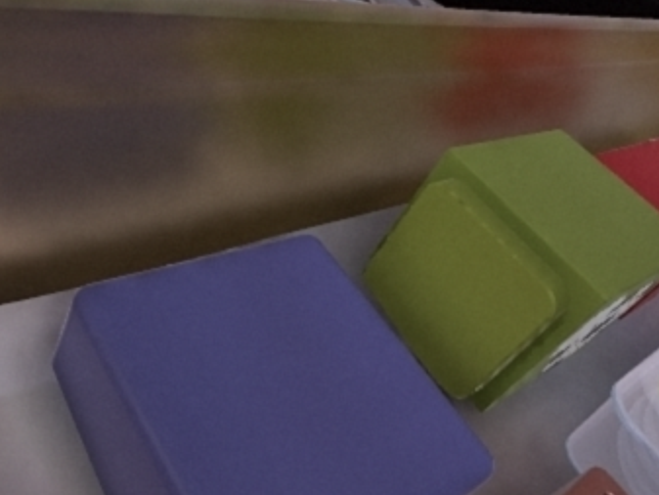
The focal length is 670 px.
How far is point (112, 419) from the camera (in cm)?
7.0
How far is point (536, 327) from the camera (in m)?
0.094
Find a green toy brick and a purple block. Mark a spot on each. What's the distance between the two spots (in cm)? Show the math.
Green toy brick: at (540, 222), depth ~ 9.9 cm
Purple block: at (323, 454), depth ~ 7.0 cm
Offset in the image plane ~ 4.3 cm
Depth offset = 9.9 - 7.0 = 2.9 cm
Distance = sqrt(offset in the image plane**2 + depth offset**2) = sqrt(4.3**2 + 2.9**2) = 5.2 cm
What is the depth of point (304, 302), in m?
0.086
